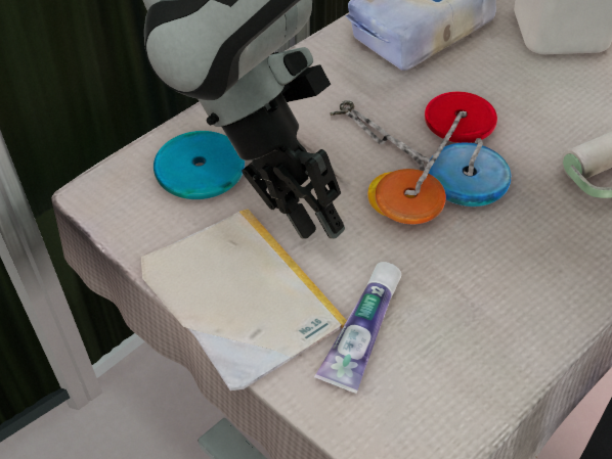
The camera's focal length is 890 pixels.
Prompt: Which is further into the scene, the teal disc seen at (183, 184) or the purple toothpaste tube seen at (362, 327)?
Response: The teal disc.

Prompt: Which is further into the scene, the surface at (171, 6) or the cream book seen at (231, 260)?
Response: The cream book seen at (231, 260).

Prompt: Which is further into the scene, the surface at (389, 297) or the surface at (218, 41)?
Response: The surface at (389, 297).

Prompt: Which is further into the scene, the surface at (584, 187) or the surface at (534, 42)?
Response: The surface at (534, 42).

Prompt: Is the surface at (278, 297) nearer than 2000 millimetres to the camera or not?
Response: Yes.

